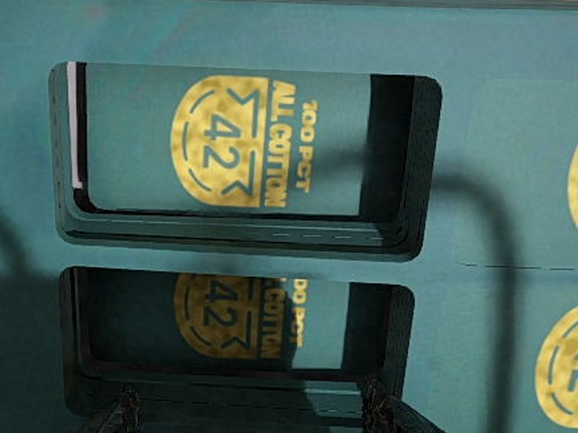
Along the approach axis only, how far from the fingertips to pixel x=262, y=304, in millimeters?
42 mm
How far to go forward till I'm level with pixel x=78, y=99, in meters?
0.068 m
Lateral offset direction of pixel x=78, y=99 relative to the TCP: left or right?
left
